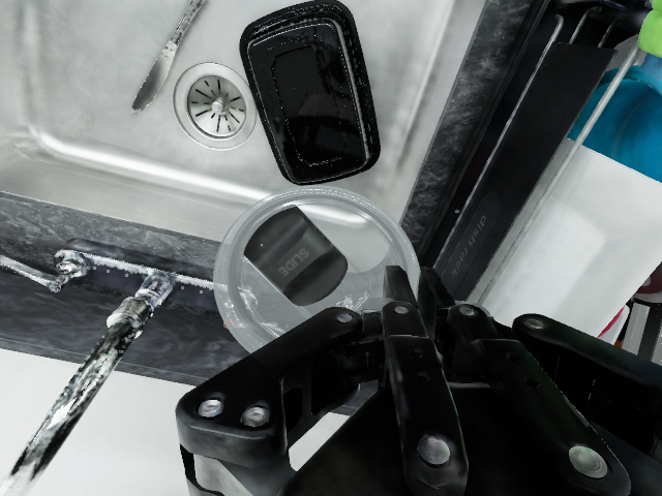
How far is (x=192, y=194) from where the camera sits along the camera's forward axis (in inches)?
22.76

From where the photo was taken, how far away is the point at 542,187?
294 millimetres

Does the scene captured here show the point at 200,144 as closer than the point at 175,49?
No

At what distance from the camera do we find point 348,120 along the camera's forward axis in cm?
48.8

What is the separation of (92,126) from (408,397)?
62.6 cm

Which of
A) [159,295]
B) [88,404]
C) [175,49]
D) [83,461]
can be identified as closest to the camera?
[88,404]

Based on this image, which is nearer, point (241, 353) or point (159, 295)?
point (159, 295)

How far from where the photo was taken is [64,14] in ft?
1.592

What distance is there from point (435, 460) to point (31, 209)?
0.554 meters

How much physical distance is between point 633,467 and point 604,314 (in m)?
0.170

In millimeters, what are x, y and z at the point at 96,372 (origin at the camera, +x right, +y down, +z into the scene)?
(-140, 74, 232)

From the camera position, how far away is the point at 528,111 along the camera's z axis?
301 mm

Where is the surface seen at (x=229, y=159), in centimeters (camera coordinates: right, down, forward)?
(-15.1, -13.1, 57.6)

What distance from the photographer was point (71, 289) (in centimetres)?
51.9

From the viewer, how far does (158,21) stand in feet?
1.600

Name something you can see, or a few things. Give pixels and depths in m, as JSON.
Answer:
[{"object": "faucet handle", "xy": [7, 264], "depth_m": 0.425}, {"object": "steel table knife", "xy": [167, 55], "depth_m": 0.503}, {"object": "sink drain strainer", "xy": [218, 115], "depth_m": 0.568}]

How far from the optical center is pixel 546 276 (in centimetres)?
27.1

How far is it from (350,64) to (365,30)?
0.173ft
